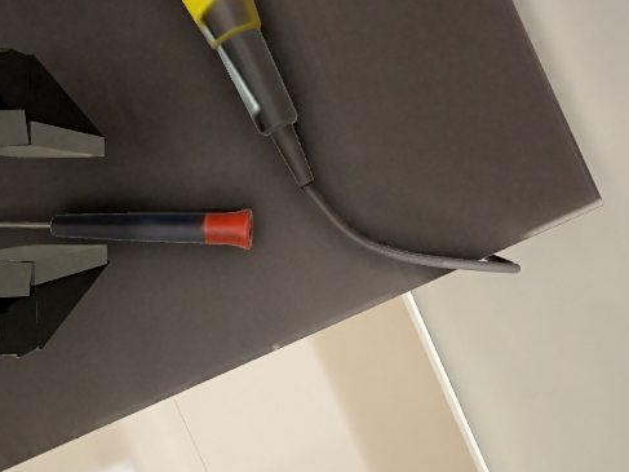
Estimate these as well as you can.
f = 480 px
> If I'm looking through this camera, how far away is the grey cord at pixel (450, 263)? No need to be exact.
Approx. 20 centimetres.
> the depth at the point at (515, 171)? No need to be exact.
Approx. 21 centimetres.
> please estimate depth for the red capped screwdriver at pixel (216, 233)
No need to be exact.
Approx. 19 centimetres.
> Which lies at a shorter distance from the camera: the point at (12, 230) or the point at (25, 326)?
The point at (25, 326).
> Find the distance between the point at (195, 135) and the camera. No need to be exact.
Approx. 20 centimetres.
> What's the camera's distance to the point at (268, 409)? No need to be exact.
Approx. 97 centimetres.
